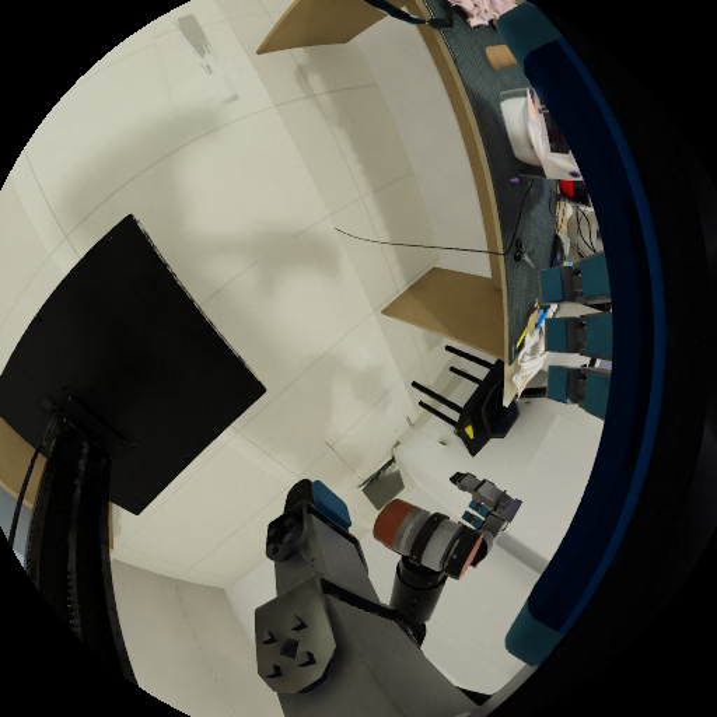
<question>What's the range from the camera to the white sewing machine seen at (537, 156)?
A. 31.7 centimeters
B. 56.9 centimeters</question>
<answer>A</answer>
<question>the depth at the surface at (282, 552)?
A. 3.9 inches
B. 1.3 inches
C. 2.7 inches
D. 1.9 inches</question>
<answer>C</answer>
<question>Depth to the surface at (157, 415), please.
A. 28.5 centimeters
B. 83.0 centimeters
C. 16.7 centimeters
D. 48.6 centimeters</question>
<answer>D</answer>
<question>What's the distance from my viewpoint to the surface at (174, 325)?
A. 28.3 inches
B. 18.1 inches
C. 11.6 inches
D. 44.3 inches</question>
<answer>B</answer>
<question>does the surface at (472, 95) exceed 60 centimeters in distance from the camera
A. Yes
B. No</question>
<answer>B</answer>
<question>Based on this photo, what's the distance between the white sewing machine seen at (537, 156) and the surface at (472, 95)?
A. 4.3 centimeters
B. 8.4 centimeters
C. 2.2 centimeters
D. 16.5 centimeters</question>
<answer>D</answer>
